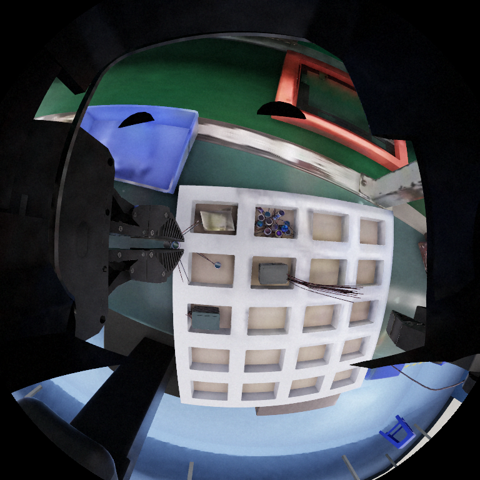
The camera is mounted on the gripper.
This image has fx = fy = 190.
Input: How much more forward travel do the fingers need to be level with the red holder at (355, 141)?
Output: Looks like 67 millimeters.
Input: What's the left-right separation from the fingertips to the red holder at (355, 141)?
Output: 272 millimeters right, more or less.
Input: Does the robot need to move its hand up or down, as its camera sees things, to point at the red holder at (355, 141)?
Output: Shift up, then it points at the red holder at (355, 141).
